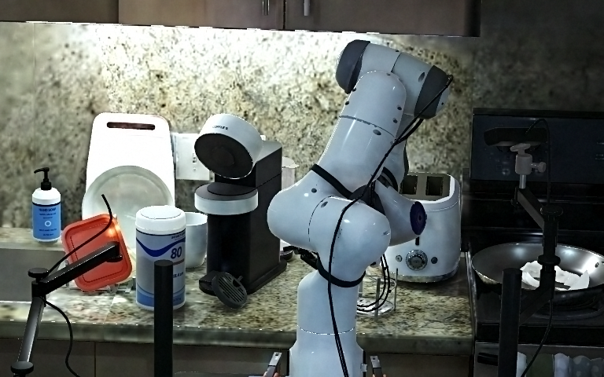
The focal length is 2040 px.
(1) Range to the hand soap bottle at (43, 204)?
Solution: roughly 4.80 m
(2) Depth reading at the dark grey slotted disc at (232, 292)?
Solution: roughly 4.47 m
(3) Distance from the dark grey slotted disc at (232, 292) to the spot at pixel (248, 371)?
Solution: roughly 0.19 m
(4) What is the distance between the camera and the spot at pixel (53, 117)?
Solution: roughly 4.83 m
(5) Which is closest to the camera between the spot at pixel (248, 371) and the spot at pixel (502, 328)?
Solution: the spot at pixel (502, 328)
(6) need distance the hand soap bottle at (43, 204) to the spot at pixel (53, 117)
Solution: roughly 0.21 m
